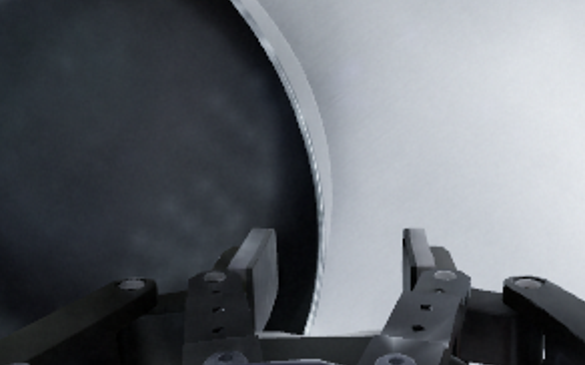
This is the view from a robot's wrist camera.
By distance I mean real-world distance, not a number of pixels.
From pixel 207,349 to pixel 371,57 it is 219 millimeters.
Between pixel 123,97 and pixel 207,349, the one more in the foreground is pixel 207,349.
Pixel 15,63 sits 312 millimeters from the camera.
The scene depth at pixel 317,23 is 294 millimeters.
